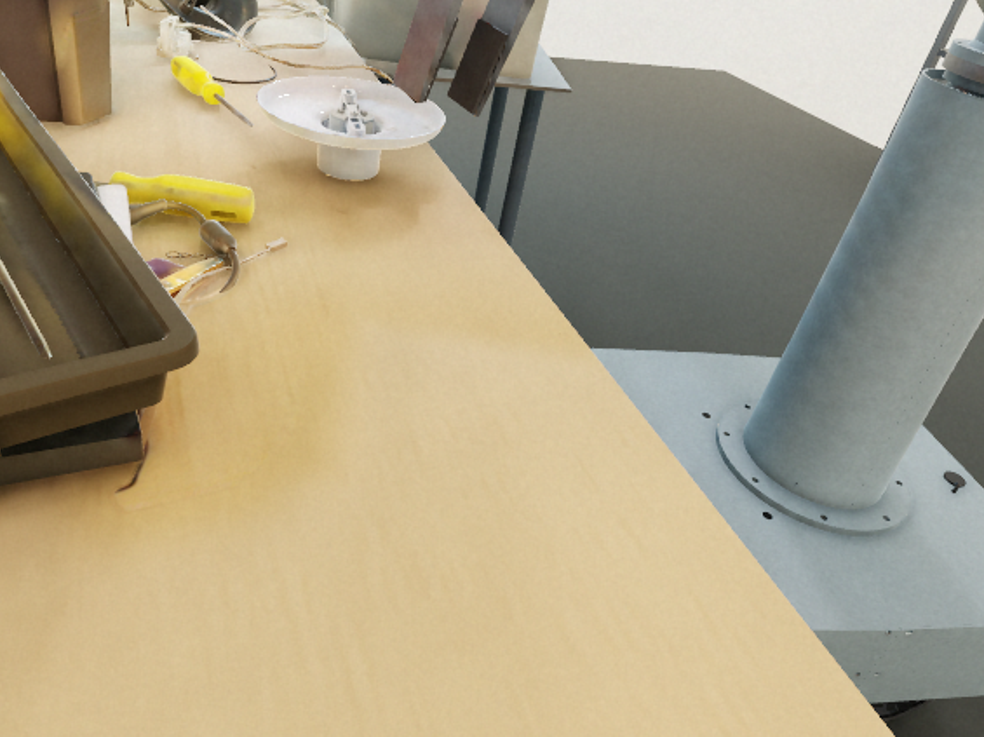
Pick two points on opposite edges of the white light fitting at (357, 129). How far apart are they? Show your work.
Actual size ≈ 11.7 cm
Edge pixels: (266, 117), (429, 140)
Size in pixels = √((429 − 266)² + (140 − 117)²) = 165 px
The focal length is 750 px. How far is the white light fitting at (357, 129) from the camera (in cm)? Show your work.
Distance = focal length × actual size / size in pixels = 750 × 11.7 / 165 = 53.2 cm
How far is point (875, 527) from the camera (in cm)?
91.7
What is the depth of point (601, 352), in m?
1.17
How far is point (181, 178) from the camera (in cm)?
48.4
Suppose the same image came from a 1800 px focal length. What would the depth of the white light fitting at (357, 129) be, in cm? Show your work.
Distance = focal length × actual size / size in pixels = 1800 × 11.7 / 165 = 127.6 cm
